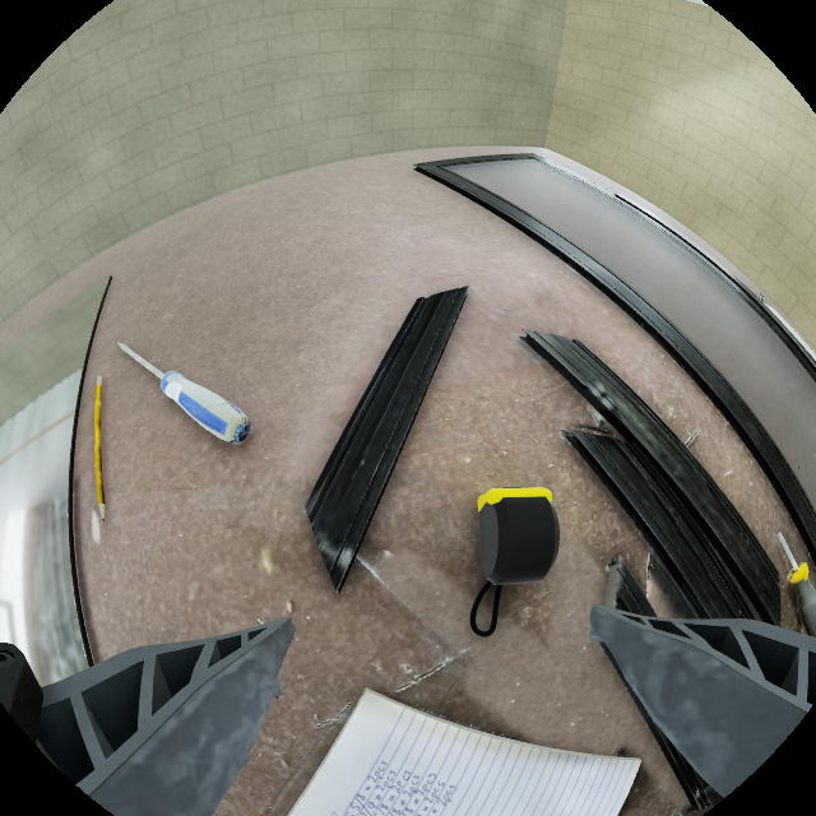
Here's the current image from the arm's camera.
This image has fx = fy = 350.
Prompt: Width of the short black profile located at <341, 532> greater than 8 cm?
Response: no

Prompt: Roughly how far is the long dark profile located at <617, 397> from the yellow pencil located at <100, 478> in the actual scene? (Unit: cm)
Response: 47.9

